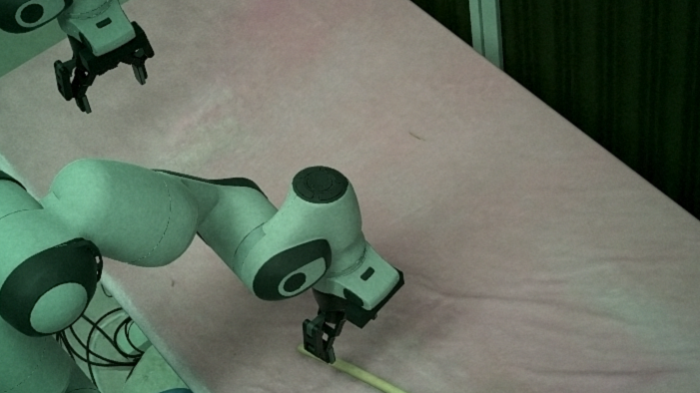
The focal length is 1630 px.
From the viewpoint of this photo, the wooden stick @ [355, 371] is 2.39 m away.
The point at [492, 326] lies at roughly 2.43 m from the camera.
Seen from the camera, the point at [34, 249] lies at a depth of 1.70 m.
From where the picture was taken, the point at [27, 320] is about 1.69 m away.
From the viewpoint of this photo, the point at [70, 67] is 2.33 m away.
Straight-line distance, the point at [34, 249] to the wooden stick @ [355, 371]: 0.80 m.
